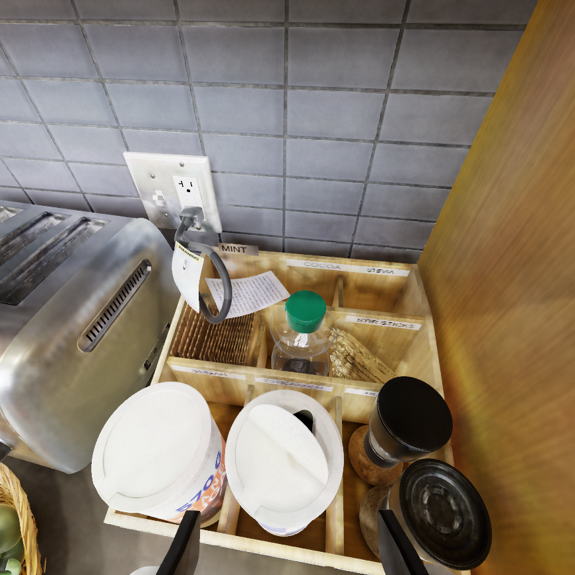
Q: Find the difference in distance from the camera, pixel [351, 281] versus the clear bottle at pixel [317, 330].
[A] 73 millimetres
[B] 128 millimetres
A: [B] 128 millimetres
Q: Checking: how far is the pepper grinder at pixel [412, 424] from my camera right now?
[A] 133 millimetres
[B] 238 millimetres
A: [B] 238 millimetres
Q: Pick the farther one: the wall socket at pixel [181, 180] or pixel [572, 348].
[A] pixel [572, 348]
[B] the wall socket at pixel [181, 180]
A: [B] the wall socket at pixel [181, 180]
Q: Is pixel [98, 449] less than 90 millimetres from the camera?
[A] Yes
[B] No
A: [B] No
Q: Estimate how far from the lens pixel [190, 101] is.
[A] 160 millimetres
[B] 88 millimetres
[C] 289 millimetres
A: [C] 289 millimetres
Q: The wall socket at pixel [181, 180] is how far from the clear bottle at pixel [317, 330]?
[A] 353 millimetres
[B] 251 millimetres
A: [B] 251 millimetres
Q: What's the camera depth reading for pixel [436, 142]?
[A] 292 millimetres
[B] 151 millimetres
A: [A] 292 millimetres
